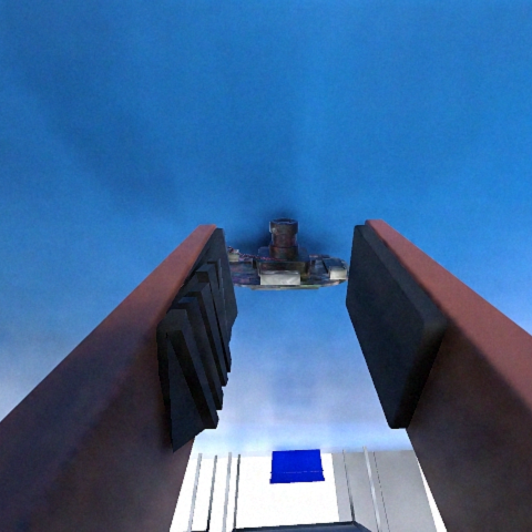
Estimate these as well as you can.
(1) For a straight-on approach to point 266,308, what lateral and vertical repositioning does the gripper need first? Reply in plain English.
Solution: Aiming the tool tip at point 266,308 without moving forward requires 0.016 m to the left and 0.095 m down.
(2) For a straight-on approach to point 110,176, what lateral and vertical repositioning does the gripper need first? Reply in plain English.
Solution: Aiming the tool tip at point 110,176 without moving forward requires 0.075 m to the left and 0.015 m up.
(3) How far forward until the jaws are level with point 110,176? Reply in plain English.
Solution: Point 110,176 lies ahead of the gripper tips, along the gripper axis, by 0.054 m.
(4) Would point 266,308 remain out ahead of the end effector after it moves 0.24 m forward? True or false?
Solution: False
